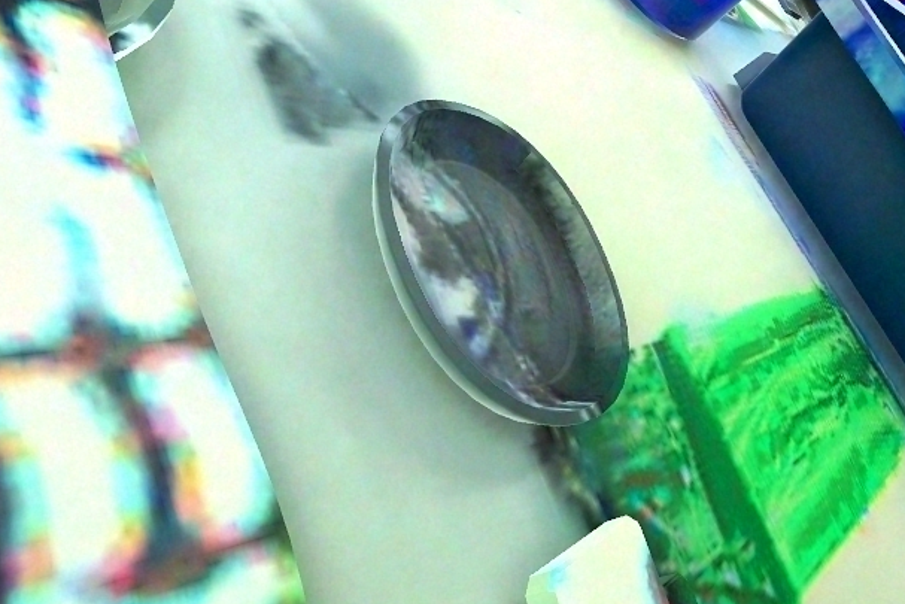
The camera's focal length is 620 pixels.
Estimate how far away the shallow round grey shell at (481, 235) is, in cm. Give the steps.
Actual size ≈ 5.5 cm
Opposite edges: (415, 103), (576, 425)
Size in pixels = sqrt((576 - 415)^2 + (425 - 103)^2) = 360 px
Depth = focal length * actual size / size in pixels = 620 * 5.5 / 360 = 9.5 cm
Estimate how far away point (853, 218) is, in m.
0.209
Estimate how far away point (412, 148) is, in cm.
9.9
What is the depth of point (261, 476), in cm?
5.3
